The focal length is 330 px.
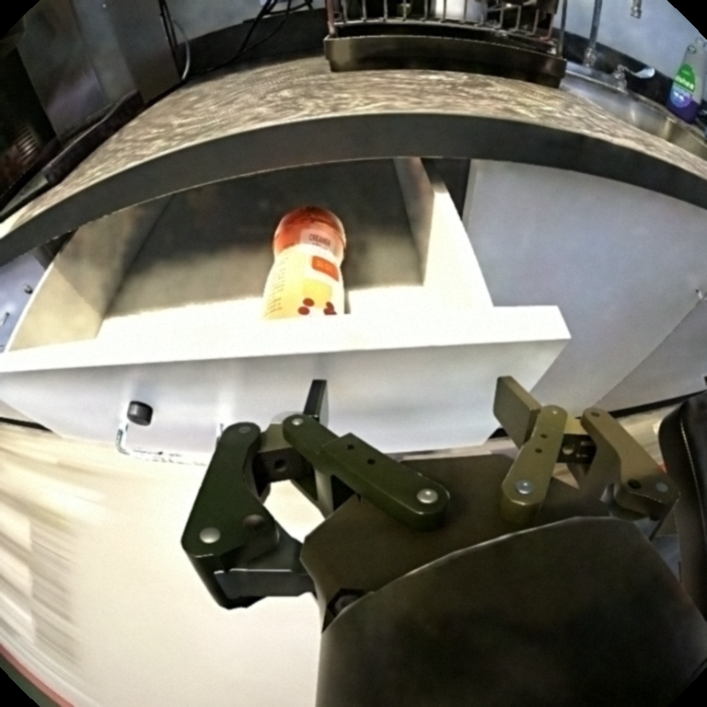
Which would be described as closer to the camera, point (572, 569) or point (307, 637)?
point (572, 569)

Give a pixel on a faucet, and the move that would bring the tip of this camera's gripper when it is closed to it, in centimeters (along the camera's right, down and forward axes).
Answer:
(591, 71), offset (51.3, -66.1, 22.4)

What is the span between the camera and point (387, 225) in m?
0.39

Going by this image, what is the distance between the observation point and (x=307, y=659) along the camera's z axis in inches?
23.70

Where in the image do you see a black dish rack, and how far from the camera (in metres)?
(485, 52), 0.233 metres

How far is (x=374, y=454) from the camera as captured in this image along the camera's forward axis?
0.282 ft

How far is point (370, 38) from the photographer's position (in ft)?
0.76

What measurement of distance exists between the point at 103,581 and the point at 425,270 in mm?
1343

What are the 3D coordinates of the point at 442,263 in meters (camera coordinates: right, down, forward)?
(0.068, -0.069, 0.238)

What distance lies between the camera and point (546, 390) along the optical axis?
0.59 metres

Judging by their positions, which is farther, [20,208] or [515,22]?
[20,208]

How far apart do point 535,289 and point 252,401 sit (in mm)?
335

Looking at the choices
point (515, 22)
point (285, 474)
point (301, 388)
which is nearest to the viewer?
point (285, 474)

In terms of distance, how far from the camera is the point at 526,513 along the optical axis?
0.211ft

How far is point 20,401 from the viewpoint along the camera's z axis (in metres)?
0.20

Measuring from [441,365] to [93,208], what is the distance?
12.62 inches

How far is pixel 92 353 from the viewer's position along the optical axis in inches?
5.68

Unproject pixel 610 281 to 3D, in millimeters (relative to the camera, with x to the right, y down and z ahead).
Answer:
(329, -92, 318)

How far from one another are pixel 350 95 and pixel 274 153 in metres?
0.09
